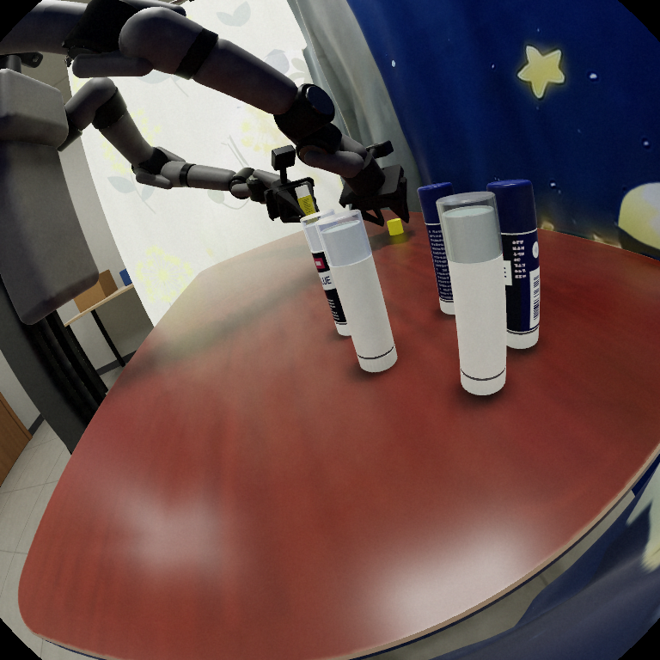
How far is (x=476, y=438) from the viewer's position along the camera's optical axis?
11.7 centimetres

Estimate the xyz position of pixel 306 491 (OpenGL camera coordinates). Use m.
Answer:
(-0.011, -0.072, -0.121)

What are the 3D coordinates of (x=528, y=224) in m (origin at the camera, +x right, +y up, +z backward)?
(0.098, 0.052, -0.120)

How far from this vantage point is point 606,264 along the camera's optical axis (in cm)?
19.8

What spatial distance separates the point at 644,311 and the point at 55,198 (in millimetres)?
717

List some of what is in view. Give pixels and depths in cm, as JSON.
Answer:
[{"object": "capped white glue stick", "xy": [472, 296], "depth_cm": 11.4}]

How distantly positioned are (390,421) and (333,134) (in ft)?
1.25

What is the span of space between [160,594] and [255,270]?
56.8cm

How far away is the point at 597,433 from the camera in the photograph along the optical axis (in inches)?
3.48

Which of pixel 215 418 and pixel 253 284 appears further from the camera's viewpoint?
pixel 253 284

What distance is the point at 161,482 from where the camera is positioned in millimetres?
144

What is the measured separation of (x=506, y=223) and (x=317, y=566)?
0.17 m

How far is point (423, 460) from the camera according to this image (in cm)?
11.7

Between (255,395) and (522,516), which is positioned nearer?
(522,516)

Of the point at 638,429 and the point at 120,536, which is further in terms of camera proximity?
the point at 120,536

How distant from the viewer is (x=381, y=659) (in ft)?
1.27

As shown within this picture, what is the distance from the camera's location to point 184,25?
162 millimetres

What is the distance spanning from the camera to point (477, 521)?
0.276 feet
